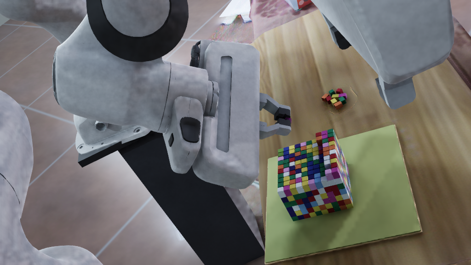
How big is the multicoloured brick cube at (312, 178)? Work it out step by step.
Actual span ≈ 9.8 cm
Opposite edges: (304, 142), (321, 214)
Span in pixels = sqrt((321 - 304)^2 + (214 - 142)^2) = 74 px
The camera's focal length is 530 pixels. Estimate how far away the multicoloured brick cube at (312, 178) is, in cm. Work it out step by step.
Depth = focal length * actual span / span in pixels = 530 * 9.8 / 74 = 70.2 cm
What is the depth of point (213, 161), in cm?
60.5
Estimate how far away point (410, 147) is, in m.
0.706
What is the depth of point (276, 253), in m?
0.662
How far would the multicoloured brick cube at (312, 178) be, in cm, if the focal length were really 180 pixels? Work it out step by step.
Depth = focal length * actual span / span in pixels = 180 * 9.8 / 74 = 23.8 cm
